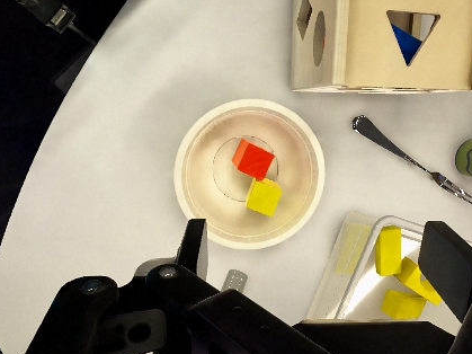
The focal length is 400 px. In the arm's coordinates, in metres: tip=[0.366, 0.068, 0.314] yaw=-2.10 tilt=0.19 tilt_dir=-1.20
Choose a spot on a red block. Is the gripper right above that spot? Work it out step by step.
Red block: pixel (246, 151)
Going straight down, the gripper lands at: (244, 157)
Offset right in the picture ≈ 0.001 m
Offset up in the picture ≈ 0.005 m
Picture right, in the arm's axes = (cos(yaw), sin(yaw)) = (cos(-2.10), sin(-2.10)) = (-0.505, -0.863)
Picture up, in the arm's axes = (-sin(yaw), cos(yaw)) = (0.863, -0.505)
Move = offset right × picture right + offset up × picture up = 0.001 × (-0.505, -0.863) + 0.005 × (0.863, -0.505) = (0.004, -0.003) m
Goal = tip + move = (0.366, 0.068) + (0.004, -0.003) = (0.370, 0.065) m
Distance to move = √(0.004² + (-0.003)²) = 0.005 m
Lined up (within 0.02 m)? 0.005 < 0.02, so yes
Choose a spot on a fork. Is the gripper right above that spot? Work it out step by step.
Fork: pixel (371, 132)
Going straight down, the gripper lands at: (244, 157)
Offset right in the picture ≈ 0.160 m
Offset up in the picture ≈ 0.022 m
Picture right, in the arm's axes = (cos(yaw), sin(yaw)) = (cos(-2.10), sin(-2.10)) = (-0.505, -0.863)
Picture up, in the arm's axes = (-sin(yaw), cos(yaw)) = (0.863, -0.505)
Move = offset right × picture right + offset up × picture up = 0.160 × (-0.505, -0.863) + 0.022 × (0.863, -0.505) = (-0.062, -0.149) m
Goal = tip + move = (0.366, 0.068) + (-0.062, -0.149) = (0.304, -0.081) m
Distance to move = √((-0.062)² + (-0.149)²) = 0.161 m
Lined up (within 0.02 m)? 0.161 ≥ 0.02, so no
